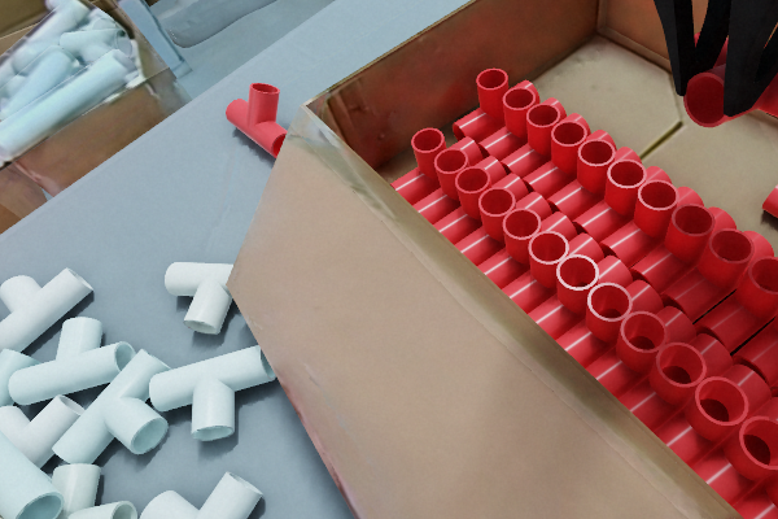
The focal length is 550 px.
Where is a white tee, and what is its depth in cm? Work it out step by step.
Position in the image: (215, 423)
Edges: (205, 360), (227, 437)
Apparent size = √((227 − 205)² + (437 − 360)²) = 80 px
True size ≈ 4.9 cm
Depth = focal length × true size ÷ apparent size = 550 × 4.9 ÷ 80 = 33.7 cm
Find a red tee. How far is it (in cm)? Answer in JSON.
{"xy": [774, 437], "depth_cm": 25.8}
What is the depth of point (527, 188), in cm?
39.7
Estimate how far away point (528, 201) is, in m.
0.369
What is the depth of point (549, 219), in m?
0.360
